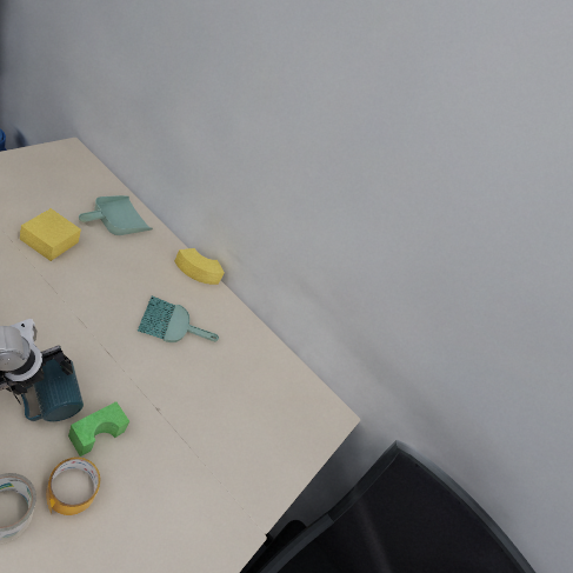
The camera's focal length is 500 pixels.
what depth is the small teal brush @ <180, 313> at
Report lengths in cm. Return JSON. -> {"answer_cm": 125.4}
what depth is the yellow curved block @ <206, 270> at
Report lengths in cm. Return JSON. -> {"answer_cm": 133.8}
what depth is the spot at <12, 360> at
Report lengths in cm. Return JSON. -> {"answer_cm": 76.8}
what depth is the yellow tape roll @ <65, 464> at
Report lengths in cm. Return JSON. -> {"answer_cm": 88.8}
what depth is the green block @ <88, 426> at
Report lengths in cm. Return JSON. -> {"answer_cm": 93.3}
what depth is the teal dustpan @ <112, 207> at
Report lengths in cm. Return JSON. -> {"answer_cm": 140.5}
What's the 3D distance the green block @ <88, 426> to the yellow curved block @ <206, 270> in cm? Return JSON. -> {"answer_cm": 53.3}
